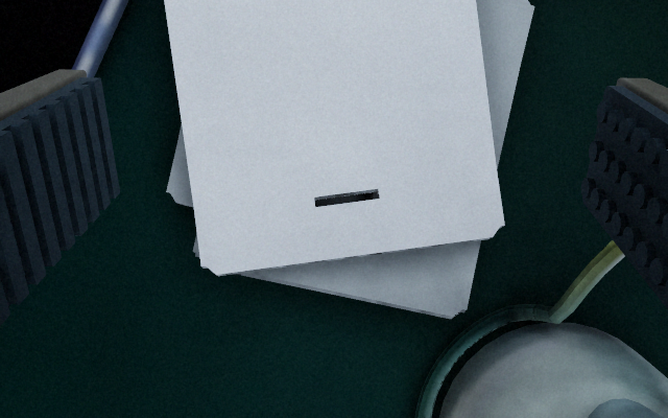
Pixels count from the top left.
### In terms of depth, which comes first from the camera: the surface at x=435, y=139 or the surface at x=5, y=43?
the surface at x=435, y=139

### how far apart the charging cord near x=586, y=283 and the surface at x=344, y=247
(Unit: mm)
about 57mm

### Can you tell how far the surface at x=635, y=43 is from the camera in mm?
about 160mm

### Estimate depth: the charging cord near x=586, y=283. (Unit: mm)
about 135mm

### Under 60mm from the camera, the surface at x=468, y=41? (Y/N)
N

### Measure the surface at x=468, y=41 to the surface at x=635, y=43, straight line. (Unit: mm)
about 64mm

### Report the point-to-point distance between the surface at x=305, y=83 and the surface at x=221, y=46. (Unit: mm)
about 19mm

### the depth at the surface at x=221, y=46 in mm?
about 125mm

